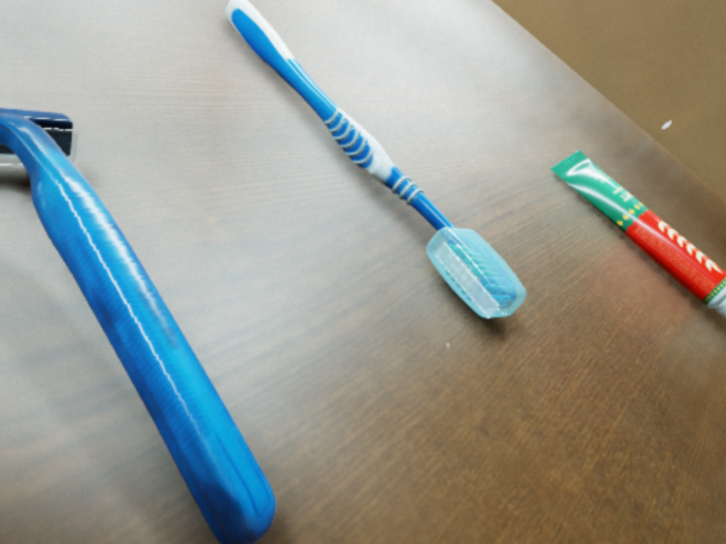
object length the toothbrush cover at 505,294 (cm):
3.9
proximity winner the toothbrush cover at 505,294 vs the blue disposable razor at 66,208:
blue disposable razor
